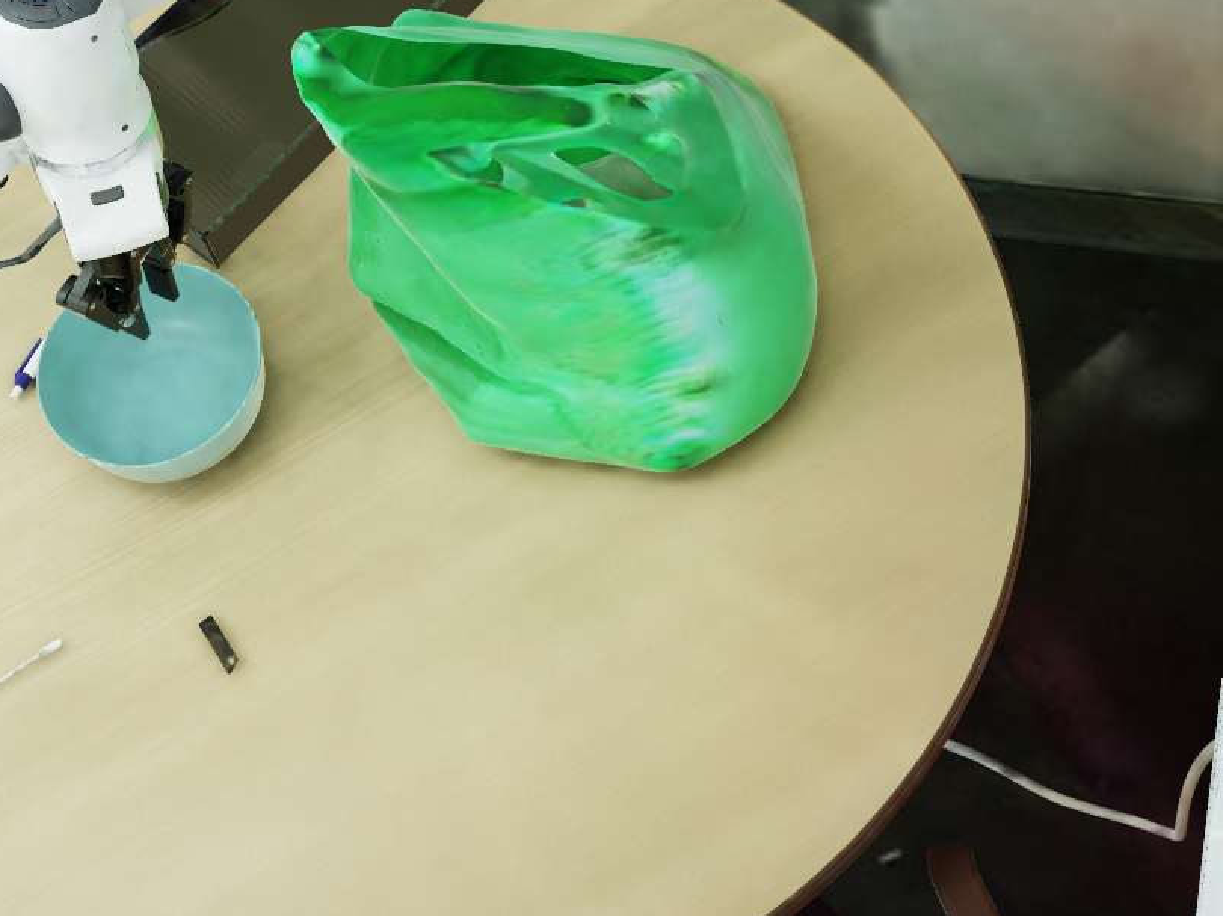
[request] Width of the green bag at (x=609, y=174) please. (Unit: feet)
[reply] roughly 1.1 feet
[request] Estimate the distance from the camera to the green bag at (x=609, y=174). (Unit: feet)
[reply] roughly 6.2 feet
